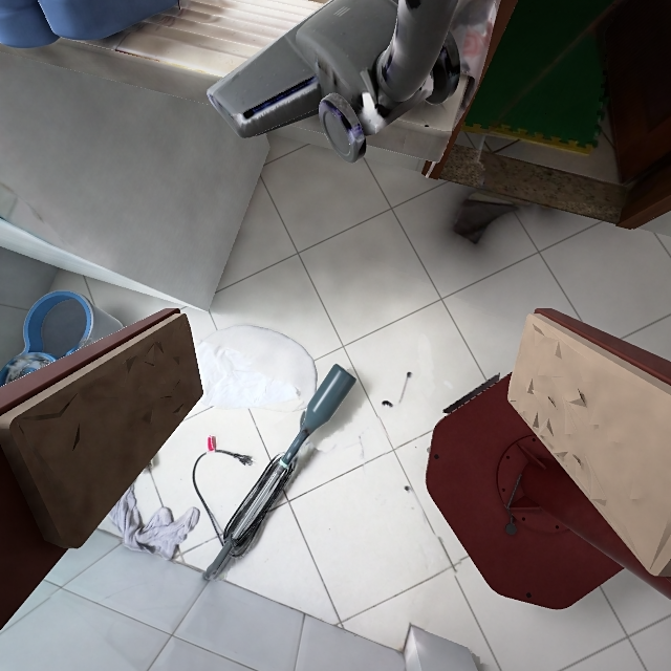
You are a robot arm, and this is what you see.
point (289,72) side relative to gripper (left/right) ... left
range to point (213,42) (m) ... 0.332
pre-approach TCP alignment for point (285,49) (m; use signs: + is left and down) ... [0.064, -0.167]
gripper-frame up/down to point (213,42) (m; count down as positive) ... -0.204
